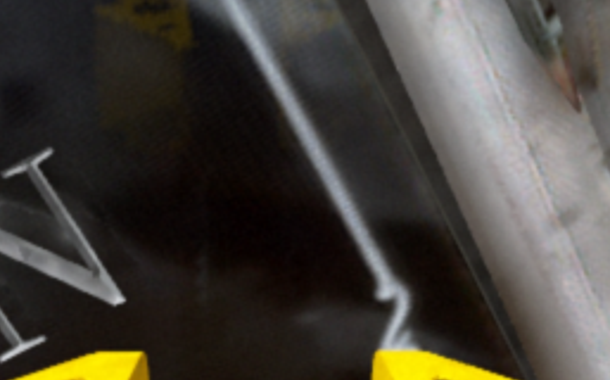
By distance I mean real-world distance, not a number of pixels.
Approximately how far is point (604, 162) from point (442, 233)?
0.128ft

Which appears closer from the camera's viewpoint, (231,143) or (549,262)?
(231,143)

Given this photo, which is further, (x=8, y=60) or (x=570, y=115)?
(x=570, y=115)

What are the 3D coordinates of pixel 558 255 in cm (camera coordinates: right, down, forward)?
(5.2, 1.3, 19.0)

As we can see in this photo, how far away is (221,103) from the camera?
0.16m

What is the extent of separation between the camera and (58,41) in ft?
0.49

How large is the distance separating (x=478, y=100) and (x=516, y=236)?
0.03 meters

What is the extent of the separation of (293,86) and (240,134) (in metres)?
0.01

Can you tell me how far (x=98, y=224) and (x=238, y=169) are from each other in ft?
0.09

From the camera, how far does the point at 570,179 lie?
7.23 inches

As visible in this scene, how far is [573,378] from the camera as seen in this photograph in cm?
20.1

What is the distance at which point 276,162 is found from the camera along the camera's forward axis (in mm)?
161

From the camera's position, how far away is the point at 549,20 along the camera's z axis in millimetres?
164

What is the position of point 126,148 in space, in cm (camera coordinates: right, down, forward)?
(-3.1, -0.7, 15.8)

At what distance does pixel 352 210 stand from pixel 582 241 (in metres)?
0.05

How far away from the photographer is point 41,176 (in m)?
0.16

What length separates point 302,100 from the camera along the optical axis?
15.7 centimetres

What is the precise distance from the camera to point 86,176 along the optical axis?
15.9 cm

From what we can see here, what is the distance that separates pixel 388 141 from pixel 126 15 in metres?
0.05

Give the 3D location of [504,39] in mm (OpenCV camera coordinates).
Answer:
(38, -29, 172)
